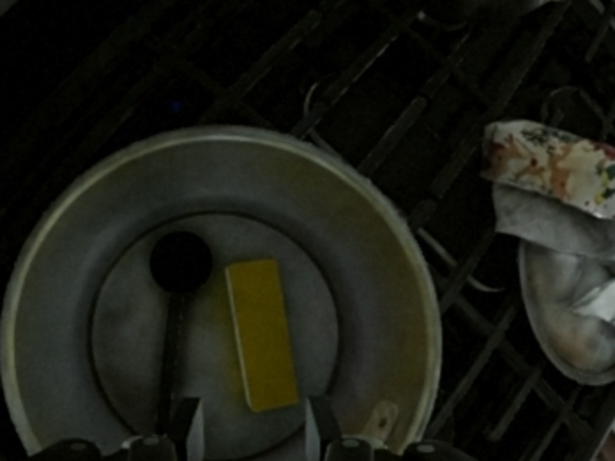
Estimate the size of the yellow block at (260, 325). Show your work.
Physical size: about 8.2 cm
Edge pixels: (249, 261), (274, 407)
Size in pixels = sqrt((274 - 249)^2 + (407 - 261)^2) = 148 px
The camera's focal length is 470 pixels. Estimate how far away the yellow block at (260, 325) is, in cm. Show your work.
Depth = focal length * physical size / size in pixels = 470 * 8.2 / 148 = 26.0 cm
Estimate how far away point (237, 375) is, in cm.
28.1
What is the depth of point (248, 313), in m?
0.26
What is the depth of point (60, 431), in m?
0.20
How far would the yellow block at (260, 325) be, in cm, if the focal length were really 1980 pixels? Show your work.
Depth = focal length * physical size / size in pixels = 1980 * 8.2 / 148 = 109.7 cm
